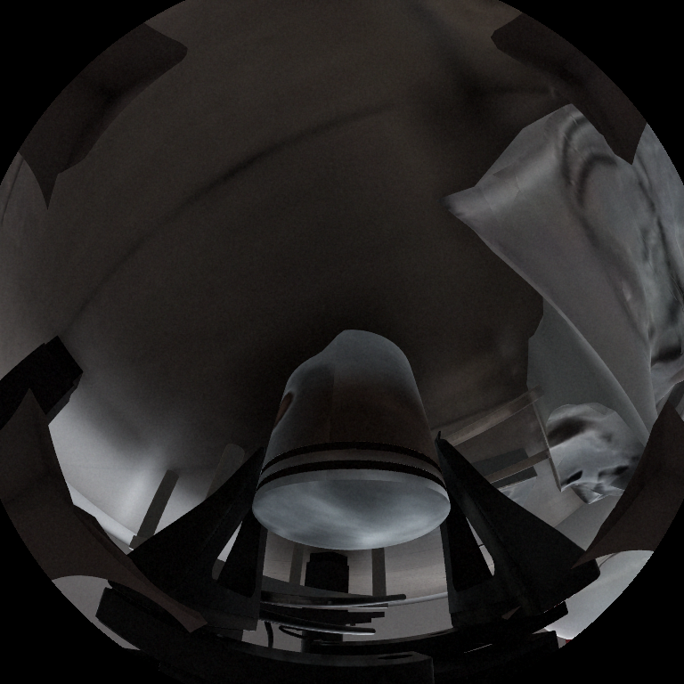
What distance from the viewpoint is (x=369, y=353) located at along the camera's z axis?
102 mm

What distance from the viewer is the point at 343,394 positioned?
0.262 ft

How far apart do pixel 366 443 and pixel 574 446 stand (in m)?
0.144

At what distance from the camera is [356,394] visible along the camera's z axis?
3.14 inches

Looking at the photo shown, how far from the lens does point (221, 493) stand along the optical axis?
0.063 m

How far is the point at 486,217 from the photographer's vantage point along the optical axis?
2.92 inches

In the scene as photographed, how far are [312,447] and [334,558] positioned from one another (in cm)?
40.1

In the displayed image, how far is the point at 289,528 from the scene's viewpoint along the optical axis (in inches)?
2.54

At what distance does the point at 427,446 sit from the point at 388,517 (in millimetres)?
25

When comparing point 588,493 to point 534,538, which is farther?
point 588,493

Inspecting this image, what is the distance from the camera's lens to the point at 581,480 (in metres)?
0.101

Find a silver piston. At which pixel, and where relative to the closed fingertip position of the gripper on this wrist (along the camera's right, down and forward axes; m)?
(359,406), offset (0.001, -0.026, -0.021)

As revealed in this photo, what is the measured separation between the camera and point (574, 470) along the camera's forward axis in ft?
0.333

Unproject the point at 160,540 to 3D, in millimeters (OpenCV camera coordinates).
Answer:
(-45, 49, 39)

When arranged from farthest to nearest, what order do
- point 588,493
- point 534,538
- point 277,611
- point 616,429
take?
1. point 277,611
2. point 588,493
3. point 616,429
4. point 534,538

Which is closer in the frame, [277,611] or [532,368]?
[532,368]

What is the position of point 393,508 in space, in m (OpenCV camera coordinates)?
(0.013, 0.043, 0.056)

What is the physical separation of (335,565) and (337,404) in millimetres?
399
